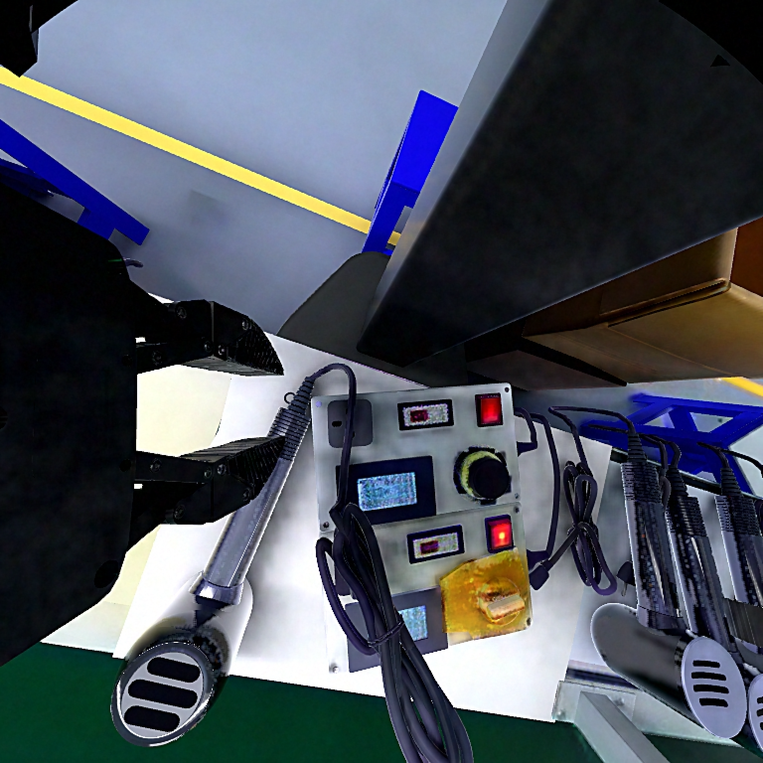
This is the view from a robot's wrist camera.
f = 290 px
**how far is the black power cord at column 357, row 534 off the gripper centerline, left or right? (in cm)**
5.9 cm right or so.

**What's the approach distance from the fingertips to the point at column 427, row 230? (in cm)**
Estimated 4.4 cm.

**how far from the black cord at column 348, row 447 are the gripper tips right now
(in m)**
Roughly 0.065 m.

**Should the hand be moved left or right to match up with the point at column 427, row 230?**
I'm going with right.

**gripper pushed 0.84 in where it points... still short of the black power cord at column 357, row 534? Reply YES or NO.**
NO.

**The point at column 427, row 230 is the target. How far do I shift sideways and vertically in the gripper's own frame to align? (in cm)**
Go 10.9 cm right and 13.9 cm up.

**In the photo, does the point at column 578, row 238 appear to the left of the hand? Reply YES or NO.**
NO.

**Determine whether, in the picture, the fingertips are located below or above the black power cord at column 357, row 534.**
The fingertips appear above the black power cord at column 357, row 534 in the picture.

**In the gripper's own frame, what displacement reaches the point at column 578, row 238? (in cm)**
Move the gripper 20.2 cm right, 10.7 cm up and 0.7 cm forward.

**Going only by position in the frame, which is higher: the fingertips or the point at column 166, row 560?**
In the frame, the fingertips appear higher than the point at column 166, row 560.

